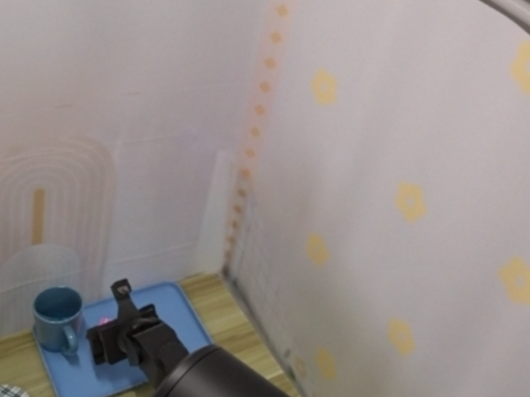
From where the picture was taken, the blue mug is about 122 cm away.
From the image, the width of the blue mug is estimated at 8 cm.
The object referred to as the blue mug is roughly 12 cm long.
